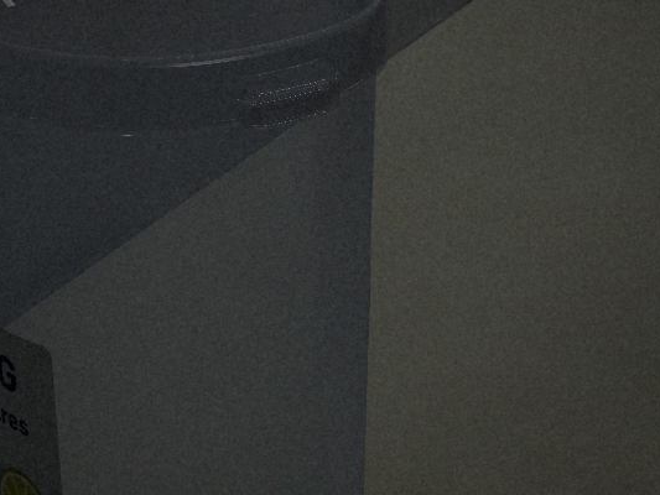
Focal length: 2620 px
<question>18 in: is the surface at (586, 437) farther than that from the camera?</question>
<answer>yes</answer>
<question>17 in: is the surface at (539, 232) farther than that from the camera?</question>
<answer>yes</answer>
<question>15 in: is the surface at (479, 223) farther than that from the camera?</question>
<answer>yes</answer>
<question>58 in: is the surface at (633, 337) farther than that from the camera?</question>
<answer>no</answer>
<question>16 in: is the surface at (426, 352) farther than that from the camera?</question>
<answer>yes</answer>
<question>20 in: is the surface at (628, 357) farther than that from the camera?</question>
<answer>yes</answer>
<question>What depth does the camera see the surface at (613, 105) at in inches?</question>
<answer>34.6 in</answer>
